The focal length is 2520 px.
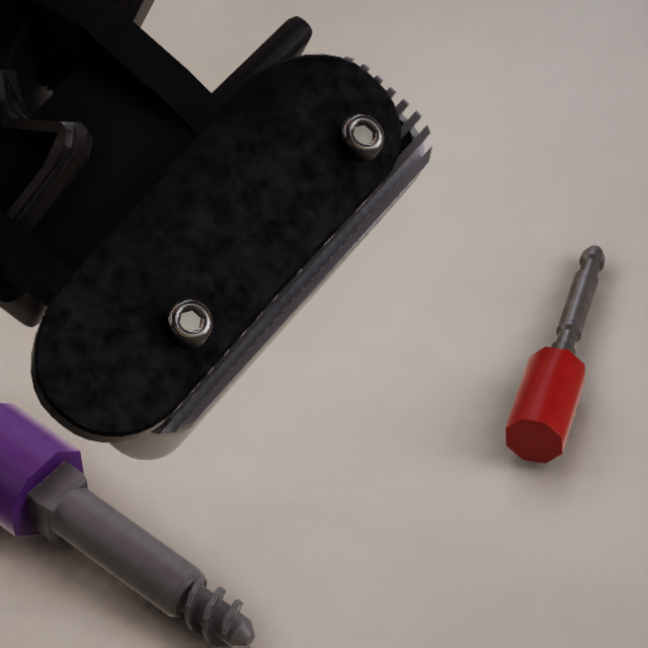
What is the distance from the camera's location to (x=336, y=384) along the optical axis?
593 mm

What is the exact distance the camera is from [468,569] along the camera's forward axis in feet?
1.808

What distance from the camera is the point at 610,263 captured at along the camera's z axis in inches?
24.08

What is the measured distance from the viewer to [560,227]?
0.622 metres

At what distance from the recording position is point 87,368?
38.4cm

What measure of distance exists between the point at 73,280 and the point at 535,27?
1.023 feet

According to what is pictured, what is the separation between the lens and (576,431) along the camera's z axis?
1.888 feet

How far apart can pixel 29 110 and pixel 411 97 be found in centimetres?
26.6

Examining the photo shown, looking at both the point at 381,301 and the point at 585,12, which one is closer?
the point at 381,301

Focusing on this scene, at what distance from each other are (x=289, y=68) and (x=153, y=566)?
165mm

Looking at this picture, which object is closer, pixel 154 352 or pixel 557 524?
pixel 154 352

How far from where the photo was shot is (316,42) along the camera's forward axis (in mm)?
680

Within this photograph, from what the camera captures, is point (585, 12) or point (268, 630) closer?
point (268, 630)

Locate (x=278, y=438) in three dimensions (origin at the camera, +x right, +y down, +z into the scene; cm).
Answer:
(-1.0, 2.7, 58.2)

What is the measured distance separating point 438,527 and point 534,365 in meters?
0.044

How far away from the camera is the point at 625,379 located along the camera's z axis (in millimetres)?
585

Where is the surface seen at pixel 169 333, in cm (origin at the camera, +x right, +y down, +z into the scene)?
(-2.4, 0.1, 38.7)
